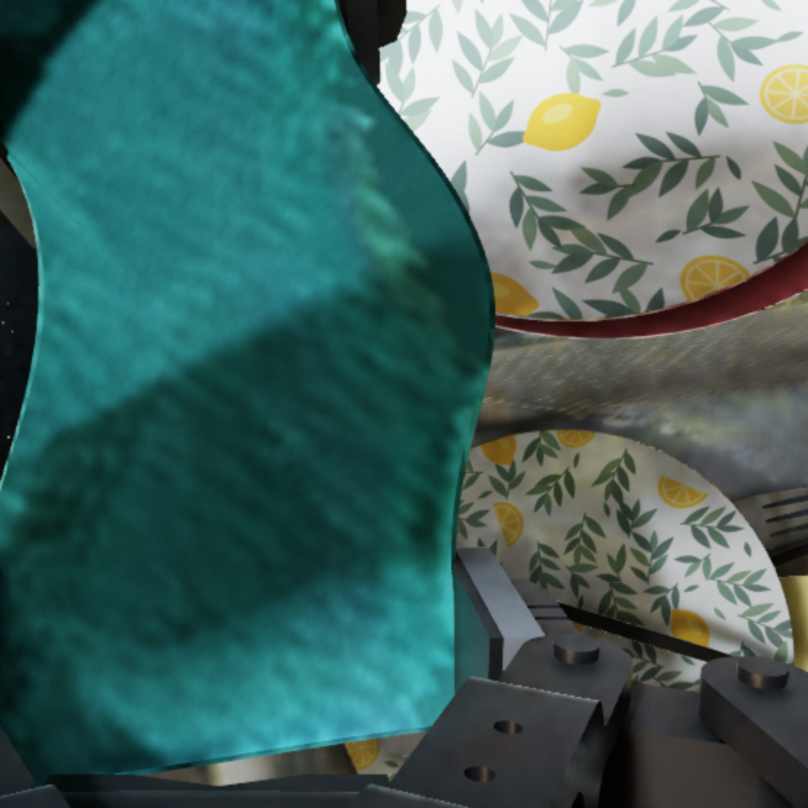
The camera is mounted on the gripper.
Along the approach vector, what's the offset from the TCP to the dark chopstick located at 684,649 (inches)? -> 12.5
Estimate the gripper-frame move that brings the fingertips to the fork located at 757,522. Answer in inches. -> 9.2 right / 3.7 down / 14.0 forward
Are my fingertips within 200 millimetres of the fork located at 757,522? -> no
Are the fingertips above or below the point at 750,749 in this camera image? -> above
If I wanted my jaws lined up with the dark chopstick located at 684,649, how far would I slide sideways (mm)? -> 190 right
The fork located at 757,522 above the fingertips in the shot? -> yes
